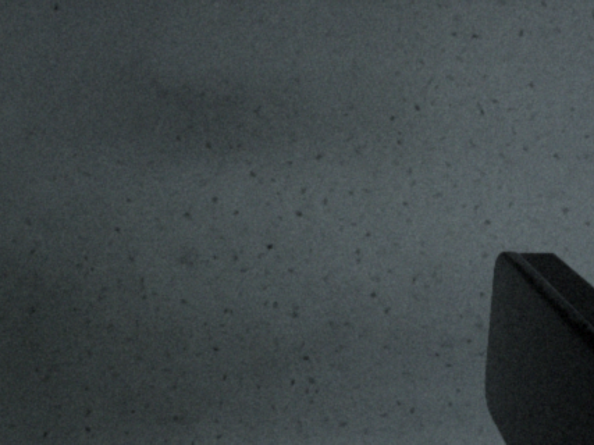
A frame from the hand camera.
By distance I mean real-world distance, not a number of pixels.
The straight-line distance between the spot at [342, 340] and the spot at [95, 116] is 15.3 centimetres.
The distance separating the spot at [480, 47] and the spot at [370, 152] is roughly 7.2 centimetres.
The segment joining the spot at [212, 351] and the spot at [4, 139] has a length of 13.7 centimetres.
